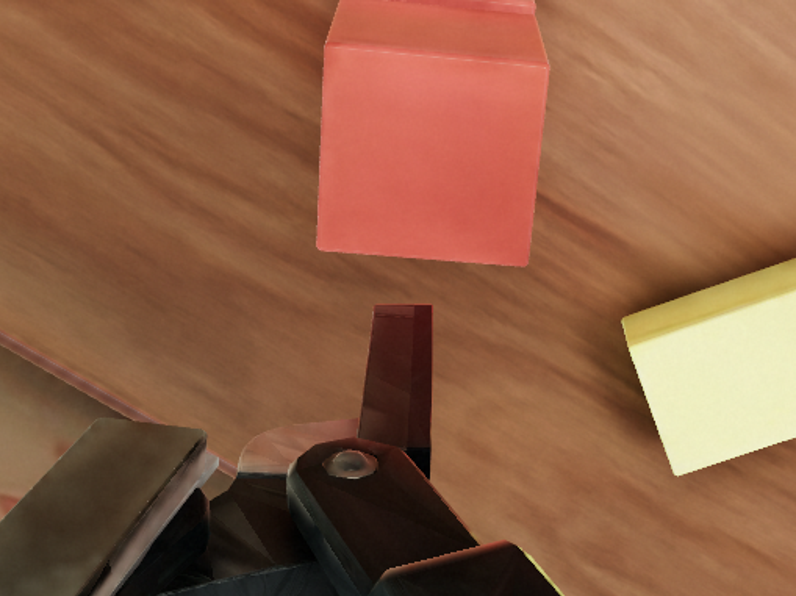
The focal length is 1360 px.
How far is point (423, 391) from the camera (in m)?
0.143
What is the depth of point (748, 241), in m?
0.253
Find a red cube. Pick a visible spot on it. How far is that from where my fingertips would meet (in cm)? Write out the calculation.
Where the fingertips would meet: pixel (655, 365), depth ≈ 17.5 cm
Red cube: pixel (452, 80), depth ≈ 17.7 cm
Forward = object depth - fingertip depth = 17.7 - 17.5 = 0.2 cm
Right of the fingertips ≈ -2.6 cm
Down from the fingertips ≈ -3.7 cm
Straight-line distance = √(forward² + right² + down²) = √(0.2² + (-2.6)² + (-3.7)²) = 4.5 cm
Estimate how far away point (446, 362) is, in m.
0.261
